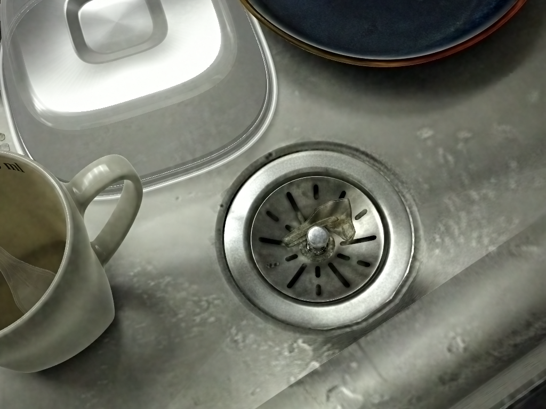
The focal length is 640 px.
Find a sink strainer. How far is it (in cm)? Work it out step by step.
Location: (325, 232)
Endpoints: (250, 239), (384, 239)
Apparent size = 384 − 250 = 134 px
True size ≈ 8.3 cm
Depth = focal length × true size ÷ apparent size = 640 × 8.3 ÷ 134 = 39.6 cm
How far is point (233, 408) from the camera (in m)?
0.35
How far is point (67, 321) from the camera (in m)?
0.30
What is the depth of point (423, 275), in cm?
37.5
